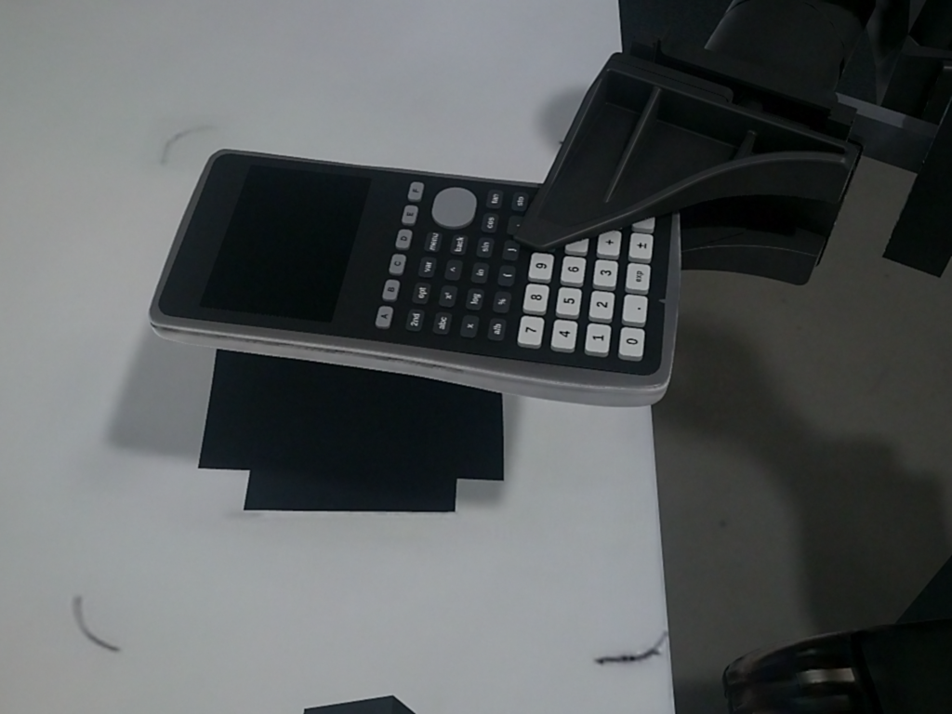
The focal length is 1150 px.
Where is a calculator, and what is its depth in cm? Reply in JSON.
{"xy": [487, 320], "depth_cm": 40.2}
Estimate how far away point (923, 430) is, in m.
1.472
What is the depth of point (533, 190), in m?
0.437
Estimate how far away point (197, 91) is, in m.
0.720
